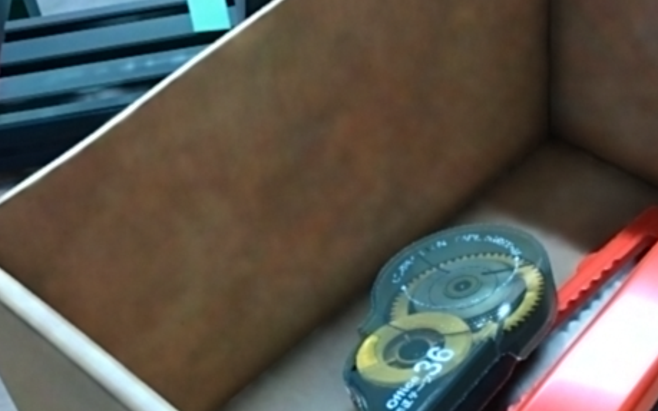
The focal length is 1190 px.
Prompt: Can you tell me whether the spot at pixel (402, 267) or the spot at pixel (171, 216) is closer to the camera?
Response: the spot at pixel (171, 216)

Prompt: Camera distance of the red stapler at (655, 310), in cm? A rough figure will do.
Response: 26 centimetres

Prompt: What distance separates the spot at pixel (227, 181) from the camera, in cm? A rough figure will do.
Response: 28 centimetres

Prompt: Estimate, in the real 3D scene, the distance from the red stapler at (655, 310) to the spot at pixel (402, 267). I need it in cm. A rough figure will do.
Response: 7 centimetres

Prompt: What's the depth to the spot at pixel (318, 82), in cm? A rough figure will do.
Response: 29 centimetres

Prompt: depth from camera for the spot at pixel (134, 391)
I need it in cm. A rough figure will do.
Response: 19 centimetres

Prompt: Camera distance of the spot at pixel (280, 131), in cm? A rough figure will do.
Response: 29 centimetres

